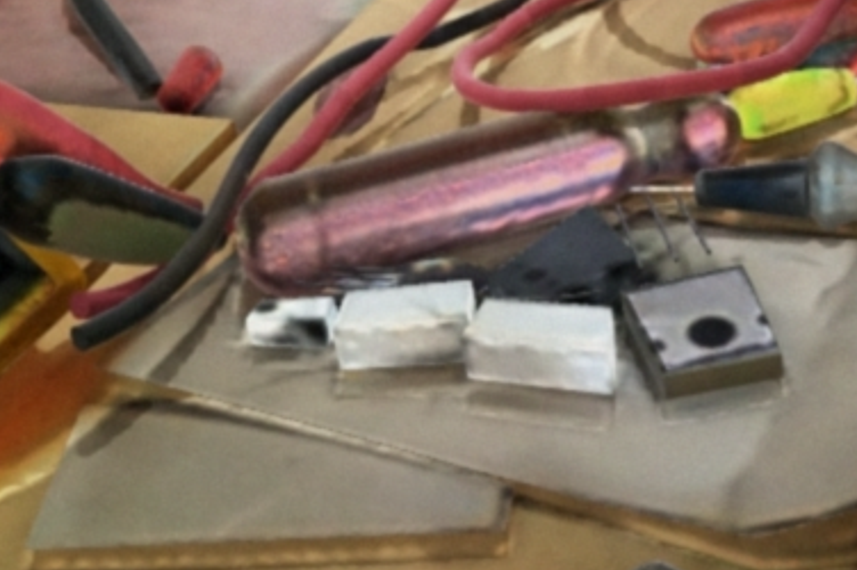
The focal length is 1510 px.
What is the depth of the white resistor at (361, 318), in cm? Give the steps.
Real span ≈ 1.3 cm
Endpoints: (359, 289), (365, 366)
Span in pixels = √((365 − 359)² + (366 − 289)²) = 77 px
Distance from the camera = focal length × real span ÷ span in pixels = 1510 × 1.3 ÷ 77 = 25.5 cm
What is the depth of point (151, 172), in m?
0.331
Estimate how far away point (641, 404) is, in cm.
24.0
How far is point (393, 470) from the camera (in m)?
0.234
